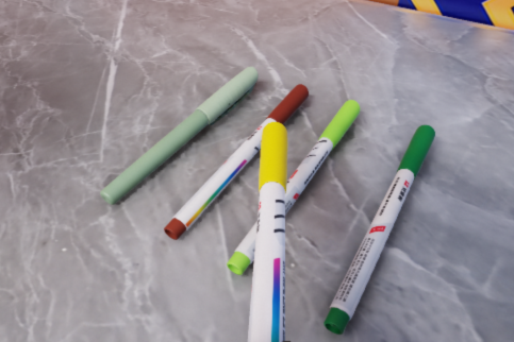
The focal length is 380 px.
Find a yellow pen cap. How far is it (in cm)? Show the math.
Pixel: (275, 170)
Edge pixels: (260, 157), (287, 157)
Size in pixels = 287 - 260 = 27 px
True size ≈ 1.1 cm
Distance from the camera = focal length * true size / size in pixels = 380 * 1.1 / 27 = 15.5 cm
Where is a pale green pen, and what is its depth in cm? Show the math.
Pixel: (156, 159)
Edge pixels: (104, 200), (205, 114)
Size in pixels = sqrt((205 - 104)^2 + (200 - 114)^2) = 133 px
True size ≈ 8.1 cm
Distance from the camera = focal length * true size / size in pixels = 380 * 8.1 / 133 = 23.1 cm
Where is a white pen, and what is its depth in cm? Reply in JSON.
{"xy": [368, 245], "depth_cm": 17.7}
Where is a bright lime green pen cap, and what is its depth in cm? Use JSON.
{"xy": [340, 120], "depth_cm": 23.8}
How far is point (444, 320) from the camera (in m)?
0.16
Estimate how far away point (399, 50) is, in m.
0.33
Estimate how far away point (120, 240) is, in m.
0.19
